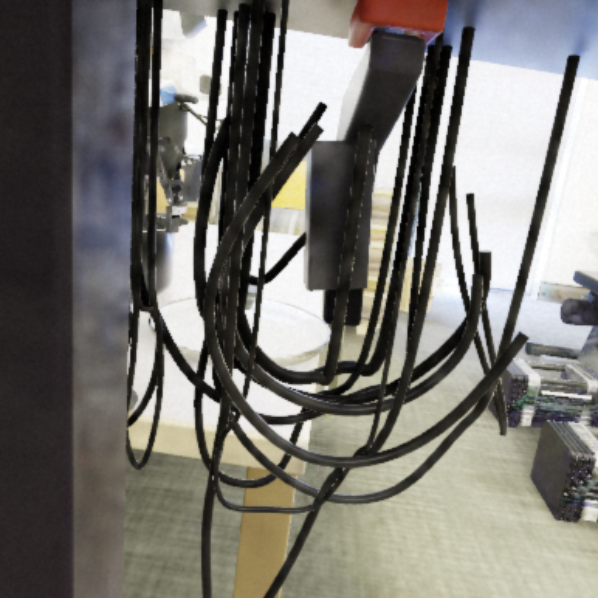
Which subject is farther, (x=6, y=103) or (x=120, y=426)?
(x=120, y=426)

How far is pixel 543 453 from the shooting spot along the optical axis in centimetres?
109.5

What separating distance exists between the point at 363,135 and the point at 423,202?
4.4 cm

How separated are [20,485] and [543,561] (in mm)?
1054

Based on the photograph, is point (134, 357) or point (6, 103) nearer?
point (6, 103)

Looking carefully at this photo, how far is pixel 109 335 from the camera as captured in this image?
12.5cm

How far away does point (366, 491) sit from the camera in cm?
103.4

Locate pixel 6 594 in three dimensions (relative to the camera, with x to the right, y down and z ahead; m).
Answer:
(-0.065, 0.065, 0.109)

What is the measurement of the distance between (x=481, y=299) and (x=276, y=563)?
13.70 inches

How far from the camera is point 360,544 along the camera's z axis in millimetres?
893

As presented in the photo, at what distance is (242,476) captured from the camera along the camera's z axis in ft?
3.397

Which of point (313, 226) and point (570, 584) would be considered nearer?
point (313, 226)

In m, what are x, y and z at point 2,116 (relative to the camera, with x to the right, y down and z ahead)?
(-0.052, -0.032, 0.080)

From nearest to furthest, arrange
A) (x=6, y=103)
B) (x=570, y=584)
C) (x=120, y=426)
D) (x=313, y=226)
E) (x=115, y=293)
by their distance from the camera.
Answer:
(x=6, y=103) < (x=115, y=293) < (x=120, y=426) < (x=313, y=226) < (x=570, y=584)

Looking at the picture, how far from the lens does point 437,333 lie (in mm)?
2093

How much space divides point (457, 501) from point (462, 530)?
0.286 feet

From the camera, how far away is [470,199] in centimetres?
20.8

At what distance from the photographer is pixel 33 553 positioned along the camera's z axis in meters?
0.106

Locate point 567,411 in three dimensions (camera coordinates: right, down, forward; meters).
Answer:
(0.763, 0.312, 1.344)

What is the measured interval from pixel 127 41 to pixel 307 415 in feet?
0.564

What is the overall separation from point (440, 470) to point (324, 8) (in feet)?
3.758

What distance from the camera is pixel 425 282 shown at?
197 mm

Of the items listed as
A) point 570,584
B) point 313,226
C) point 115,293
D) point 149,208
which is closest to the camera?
point 115,293
